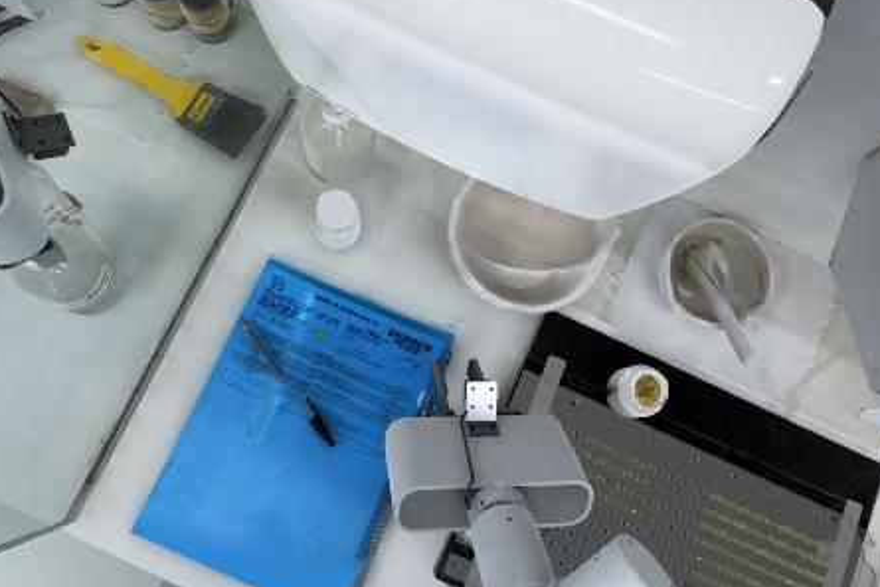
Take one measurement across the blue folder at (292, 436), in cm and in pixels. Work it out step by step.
Physical size ~ 30.9 cm
Edges: (233, 578), (352, 294)
Apparent size = sqrt((352 - 233)**2 + (578 - 294)**2) = 308 px
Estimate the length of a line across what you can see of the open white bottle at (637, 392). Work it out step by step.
Physical size ~ 6.6 cm
Edges: (607, 392), (668, 392)
Apparent size = 668 - 607 = 61 px
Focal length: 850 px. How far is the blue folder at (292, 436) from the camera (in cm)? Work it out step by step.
Distance from the camera = focal length * physical size / apparent size = 850 * 30.9 / 308 = 85.3 cm
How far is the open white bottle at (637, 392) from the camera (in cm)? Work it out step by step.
Distance from the camera = focal length * physical size / apparent size = 850 * 6.6 / 61 = 92.0 cm
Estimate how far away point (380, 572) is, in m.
0.876
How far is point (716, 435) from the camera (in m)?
0.922
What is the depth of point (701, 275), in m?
0.934
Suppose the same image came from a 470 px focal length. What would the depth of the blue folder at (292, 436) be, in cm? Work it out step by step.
Distance from the camera = focal length * physical size / apparent size = 470 * 30.9 / 308 = 47.2 cm
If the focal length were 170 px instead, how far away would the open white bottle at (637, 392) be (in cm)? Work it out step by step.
Distance from the camera = focal length * physical size / apparent size = 170 * 6.6 / 61 = 18.4 cm
